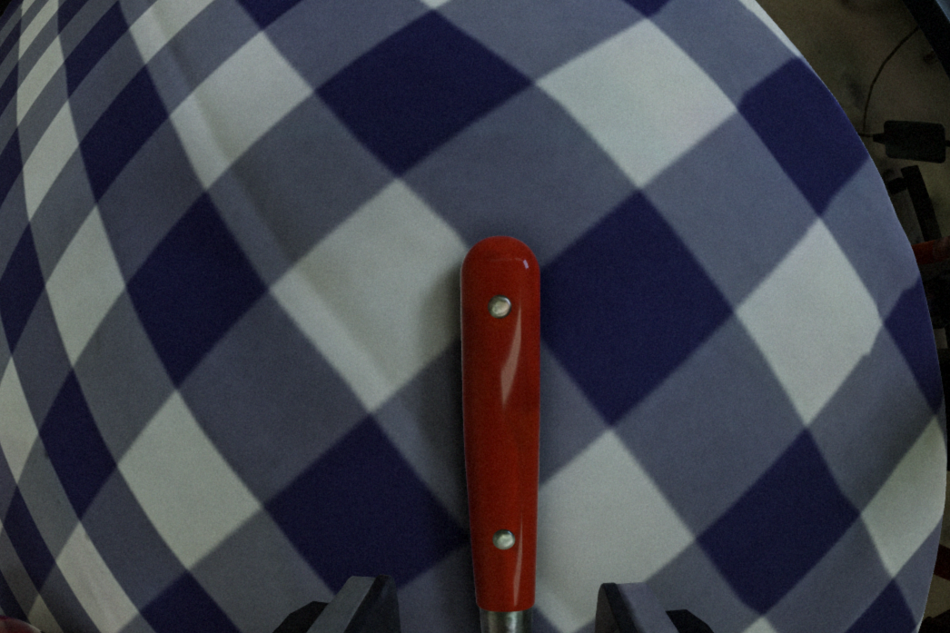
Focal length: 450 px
(1) What's the move from fingertips to the spot at (x=852, y=422), per gripper axis (centimetres)? Number only. Positive means right and down and forward.
Solution: [10, -2, 4]
(2) As viewed from the wrist camera, by how much is the spot at (x=406, y=394) above or below the gripper's line (centimetres)? Number only. Positive means down.
Solution: -3
(3) Please estimate the fingertips' distance from the spoon at (x=492, y=444). In centimetres, please. Number only.
Solution: 4
